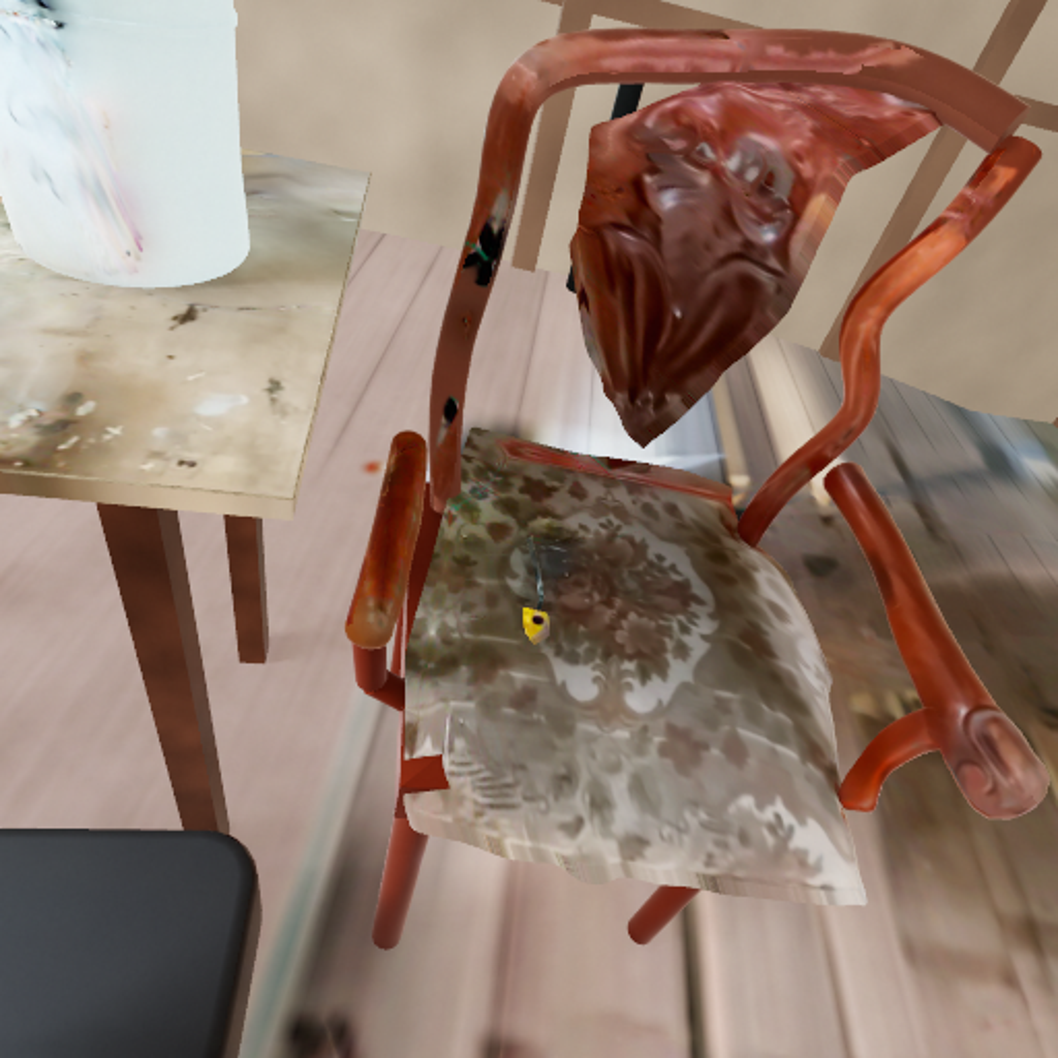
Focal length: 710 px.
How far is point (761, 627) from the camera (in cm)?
89.5
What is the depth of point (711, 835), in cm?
70.5
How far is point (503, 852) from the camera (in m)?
0.691
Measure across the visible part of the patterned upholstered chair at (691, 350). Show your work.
Actual span ≈ 86.1 cm
Edge pixels: (687, 29), (698, 892)
Span in the image = √((698 - 687)² + (892 - 29)²) = 863 px
